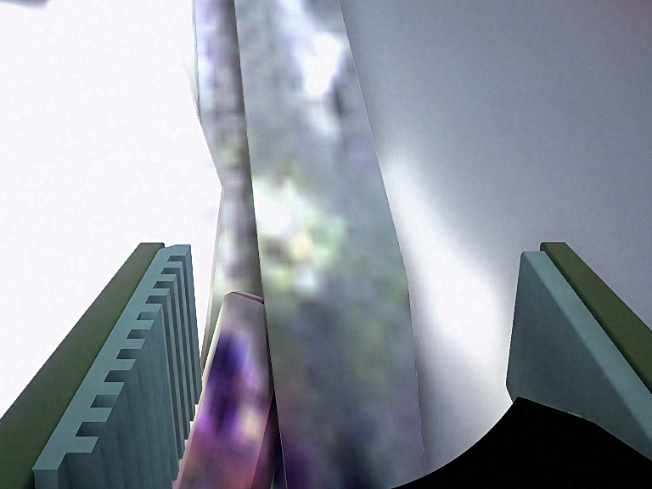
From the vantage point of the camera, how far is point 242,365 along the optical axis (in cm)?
12.1

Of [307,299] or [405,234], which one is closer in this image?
[307,299]

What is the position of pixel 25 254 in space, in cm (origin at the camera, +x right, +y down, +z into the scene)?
(-6.1, 0.2, 13.9)

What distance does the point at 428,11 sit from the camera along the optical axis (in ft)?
0.547

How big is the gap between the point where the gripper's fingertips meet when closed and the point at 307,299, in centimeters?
2.4

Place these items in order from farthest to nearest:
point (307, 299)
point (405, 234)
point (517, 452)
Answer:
point (405, 234)
point (307, 299)
point (517, 452)

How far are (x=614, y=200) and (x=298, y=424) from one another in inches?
3.34

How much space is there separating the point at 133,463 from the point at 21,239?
87 mm

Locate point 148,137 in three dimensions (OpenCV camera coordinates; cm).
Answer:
(-3.8, -2.3, 14.8)

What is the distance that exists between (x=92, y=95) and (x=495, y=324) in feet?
0.327

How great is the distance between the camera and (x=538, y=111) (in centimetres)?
15.7

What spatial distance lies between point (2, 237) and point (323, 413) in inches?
2.99

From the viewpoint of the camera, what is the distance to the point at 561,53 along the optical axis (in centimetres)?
16.2

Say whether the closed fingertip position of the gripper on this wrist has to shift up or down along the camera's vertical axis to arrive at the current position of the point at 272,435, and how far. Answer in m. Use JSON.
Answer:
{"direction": "down", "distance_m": 0.023}

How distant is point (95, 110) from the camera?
0.493 ft

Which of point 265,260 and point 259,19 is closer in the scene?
point 265,260

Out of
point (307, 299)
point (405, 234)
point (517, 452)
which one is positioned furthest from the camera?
point (405, 234)

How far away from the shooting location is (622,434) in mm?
63

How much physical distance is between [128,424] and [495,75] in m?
0.125

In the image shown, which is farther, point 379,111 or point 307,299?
point 379,111

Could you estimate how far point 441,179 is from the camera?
0.494 ft

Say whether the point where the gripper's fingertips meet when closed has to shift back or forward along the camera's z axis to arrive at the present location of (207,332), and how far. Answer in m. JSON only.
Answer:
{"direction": "forward", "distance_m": 0.034}

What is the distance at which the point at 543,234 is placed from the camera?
0.146 m

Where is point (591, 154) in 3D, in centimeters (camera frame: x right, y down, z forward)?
(5.9, -2.0, 15.3)

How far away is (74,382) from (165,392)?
0.72 inches

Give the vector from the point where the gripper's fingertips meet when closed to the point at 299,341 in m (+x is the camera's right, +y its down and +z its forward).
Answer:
(-0.008, 0.006, 0.020)

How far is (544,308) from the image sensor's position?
86 mm
